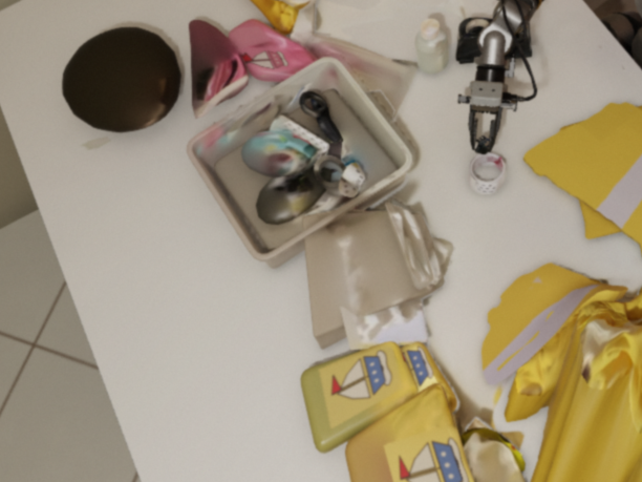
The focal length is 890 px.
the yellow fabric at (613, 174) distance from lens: 1.5 metres
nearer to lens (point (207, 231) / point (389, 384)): point (389, 384)
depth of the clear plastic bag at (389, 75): 1.7 metres
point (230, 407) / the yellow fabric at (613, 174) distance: 0.8 metres
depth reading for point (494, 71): 1.5 metres
